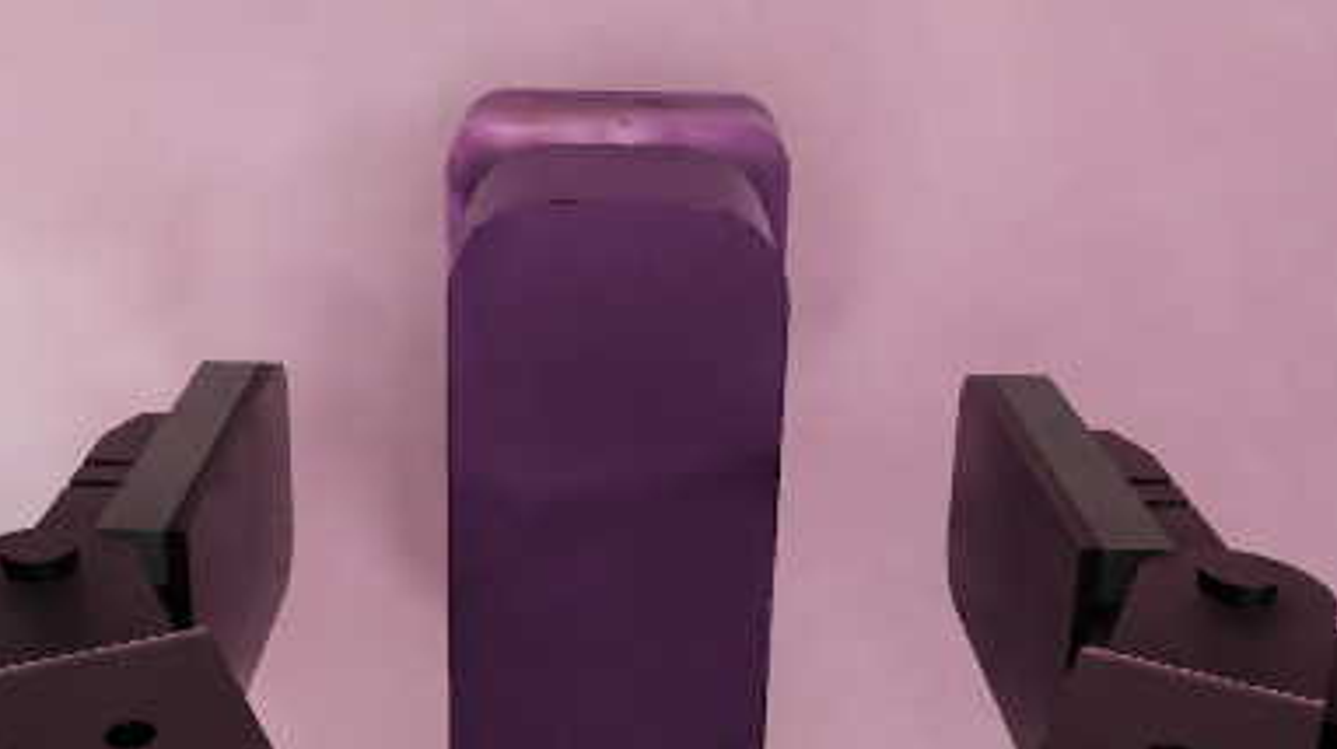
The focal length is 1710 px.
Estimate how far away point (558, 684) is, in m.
0.151
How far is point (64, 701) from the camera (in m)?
0.086
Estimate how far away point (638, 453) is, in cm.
14.5
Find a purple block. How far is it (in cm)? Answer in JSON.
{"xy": [558, 432], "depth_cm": 14.4}
